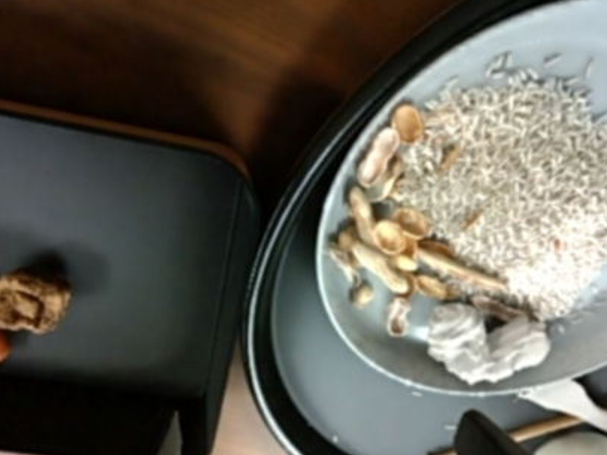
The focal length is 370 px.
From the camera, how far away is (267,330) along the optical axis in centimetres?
20.5

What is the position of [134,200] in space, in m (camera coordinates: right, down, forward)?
(-0.081, -0.012, 0.170)

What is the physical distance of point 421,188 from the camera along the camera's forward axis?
0.168 meters

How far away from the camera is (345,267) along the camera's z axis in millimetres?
188

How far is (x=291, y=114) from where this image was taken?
0.536 ft

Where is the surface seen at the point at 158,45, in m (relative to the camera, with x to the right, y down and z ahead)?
(-0.059, -0.073, 0.147)

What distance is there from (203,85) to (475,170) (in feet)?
0.388

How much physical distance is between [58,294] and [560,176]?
229 millimetres

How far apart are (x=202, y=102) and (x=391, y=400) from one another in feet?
0.698

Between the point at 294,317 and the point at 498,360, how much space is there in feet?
0.347

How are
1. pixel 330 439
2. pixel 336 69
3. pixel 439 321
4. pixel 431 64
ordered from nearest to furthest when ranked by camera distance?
pixel 431 64
pixel 336 69
pixel 439 321
pixel 330 439

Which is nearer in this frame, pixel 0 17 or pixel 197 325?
pixel 0 17

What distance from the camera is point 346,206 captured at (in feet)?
0.576

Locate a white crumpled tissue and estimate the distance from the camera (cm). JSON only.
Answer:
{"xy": [463, 348], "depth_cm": 19.3}

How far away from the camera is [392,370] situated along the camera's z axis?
20.0 centimetres

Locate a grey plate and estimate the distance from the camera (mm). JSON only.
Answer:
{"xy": [606, 49], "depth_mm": 156}

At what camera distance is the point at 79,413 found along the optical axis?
0.670 ft

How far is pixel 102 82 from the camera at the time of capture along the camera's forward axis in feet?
0.492

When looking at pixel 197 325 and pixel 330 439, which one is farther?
pixel 330 439
